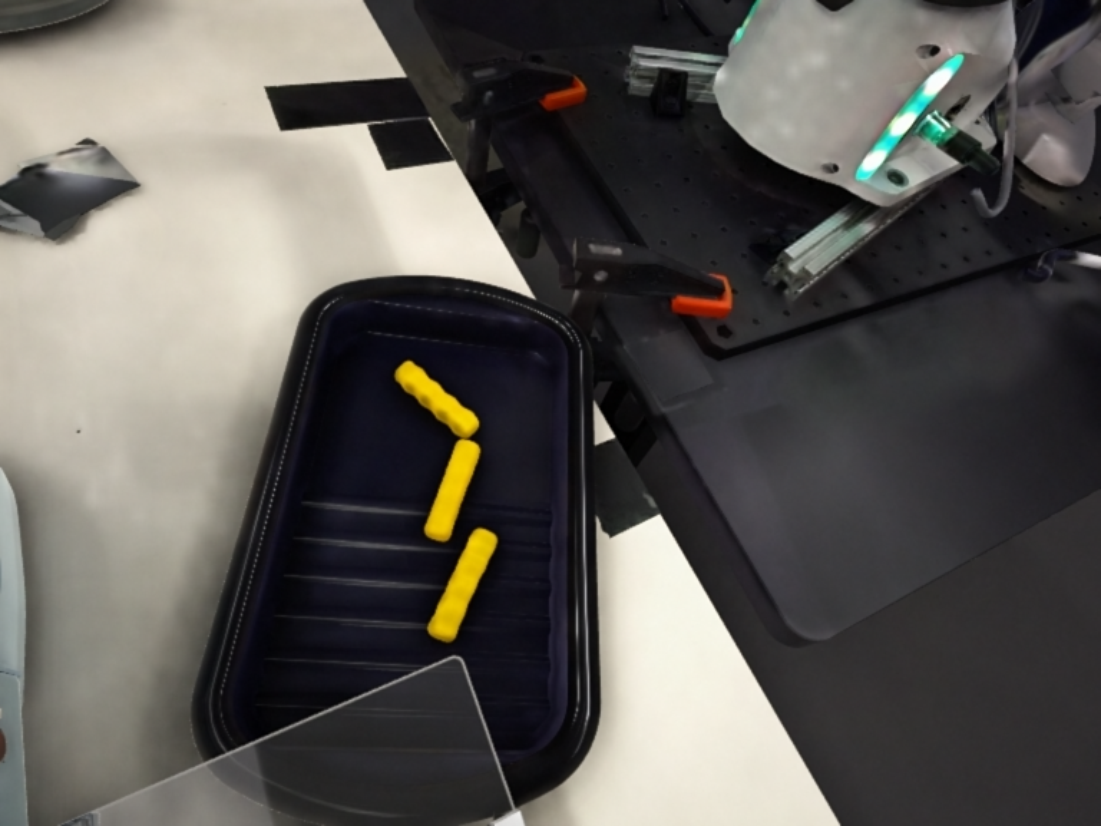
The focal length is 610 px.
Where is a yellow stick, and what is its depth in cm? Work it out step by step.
Position in the image: (443, 627)
Edges: (438, 639), (488, 531)
Apparent size = √((488 − 438)² + (639 − 531)²) = 119 px
True size ≈ 5.2 cm
Depth = focal length × true size ÷ apparent size = 610 × 5.2 ÷ 119 = 26.7 cm
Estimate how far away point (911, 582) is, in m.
0.32
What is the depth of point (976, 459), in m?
0.37
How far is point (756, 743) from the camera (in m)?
0.28
